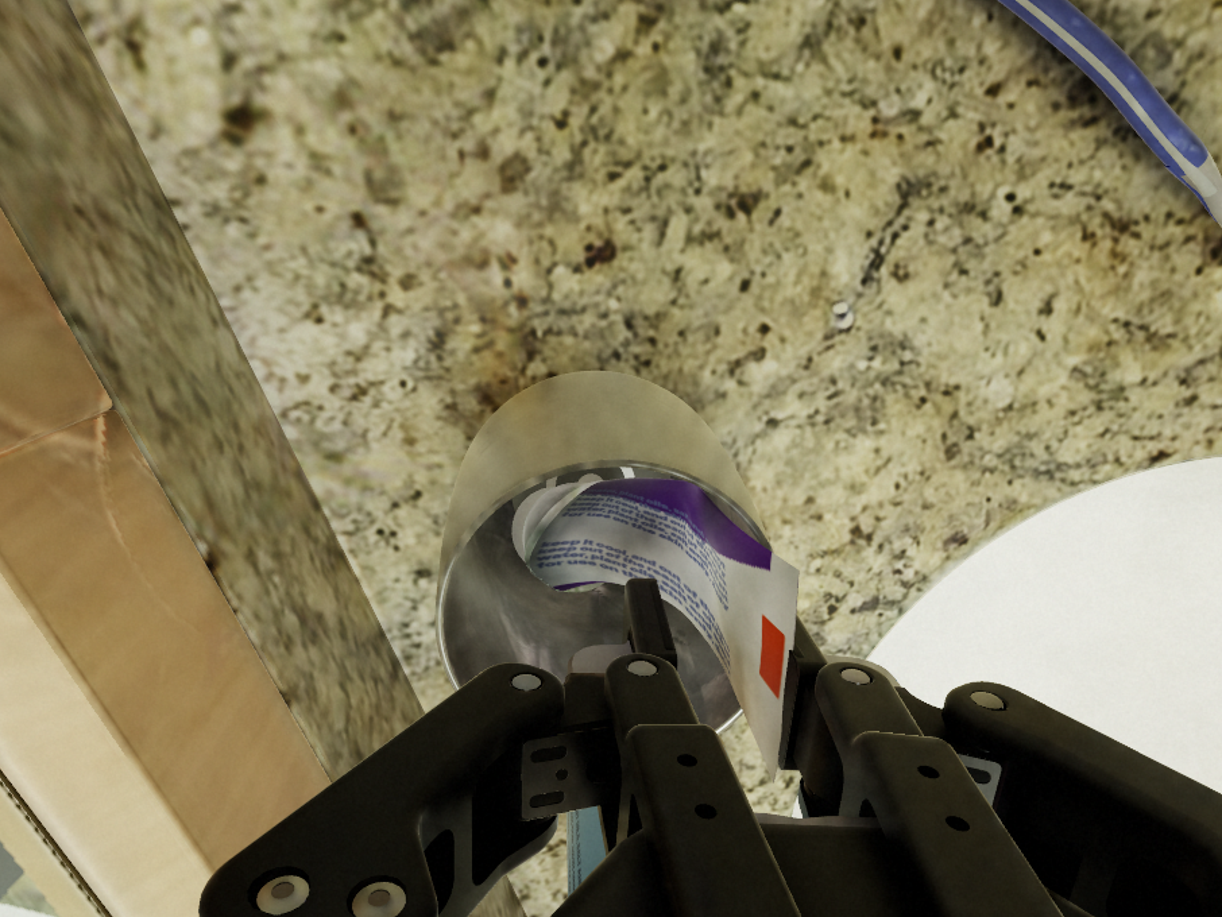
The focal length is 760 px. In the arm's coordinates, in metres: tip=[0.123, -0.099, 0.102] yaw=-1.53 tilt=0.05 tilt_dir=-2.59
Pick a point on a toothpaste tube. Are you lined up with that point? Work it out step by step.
Toothpaste tube: pixel (591, 531)
Where the gripper would land: (685, 589)
Gap right in the picture ≈ -0.022 m
Gap up in the picture ≈ 0.001 m
Picture right, in the arm's axes = (cos(yaw), sin(yaw)) = (cos(-1.53), sin(-1.53)) = (0.041, -0.999)
Picture up, in the arm's axes = (-sin(yaw), cos(yaw)) = (0.999, 0.041)
Move = gap right * picture right + gap up * picture up = -0.022 * (0.041, -0.999) + 0.001 * (0.999, 0.041) = (0.000, 0.022) m
Goal = tip + move = (0.123, -0.099) + (0.000, 0.022) = (0.123, -0.077) m
Distance to move = sqrt(0.000^2 + 0.022^2) = 0.022 m
Lined up (within 0.02 m)? 0.022 >= 0.02, so no
